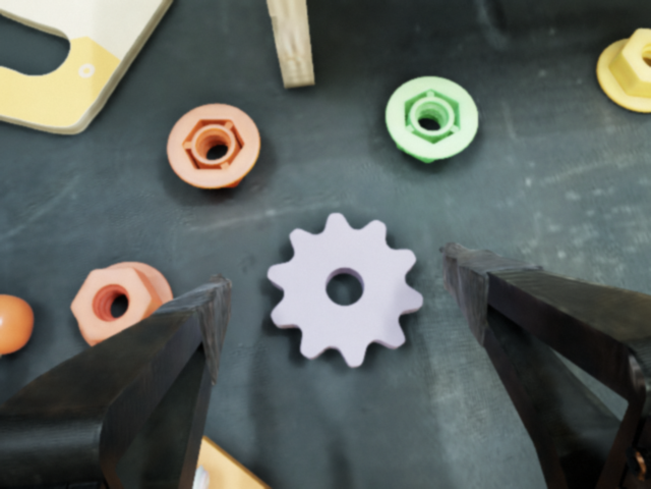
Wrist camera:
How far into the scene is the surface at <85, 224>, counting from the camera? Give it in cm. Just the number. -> 18.4
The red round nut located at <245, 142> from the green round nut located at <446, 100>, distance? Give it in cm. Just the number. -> 7.7
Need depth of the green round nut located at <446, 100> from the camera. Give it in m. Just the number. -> 0.184
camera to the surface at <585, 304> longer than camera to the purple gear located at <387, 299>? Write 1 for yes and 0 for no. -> 0
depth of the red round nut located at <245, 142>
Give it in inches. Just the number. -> 7.0
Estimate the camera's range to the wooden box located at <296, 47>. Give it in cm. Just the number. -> 17.5
